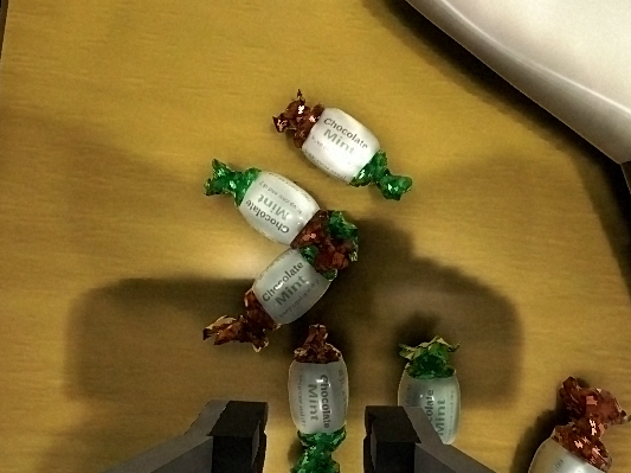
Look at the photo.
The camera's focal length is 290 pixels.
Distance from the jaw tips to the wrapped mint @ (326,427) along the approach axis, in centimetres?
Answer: approximately 0.9 cm
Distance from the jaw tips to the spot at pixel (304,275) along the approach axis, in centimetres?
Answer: approximately 0.8 cm
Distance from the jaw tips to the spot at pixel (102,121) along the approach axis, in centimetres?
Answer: approximately 2.2 cm
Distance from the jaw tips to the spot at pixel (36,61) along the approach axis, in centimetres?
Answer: approximately 2.2 cm
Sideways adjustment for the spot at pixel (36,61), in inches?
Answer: 3.9 in left
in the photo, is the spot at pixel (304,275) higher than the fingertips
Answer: yes
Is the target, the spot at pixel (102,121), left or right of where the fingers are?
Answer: left
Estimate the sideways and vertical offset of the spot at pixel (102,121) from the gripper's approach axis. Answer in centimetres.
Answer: 7.6 cm left, then 9.3 cm up
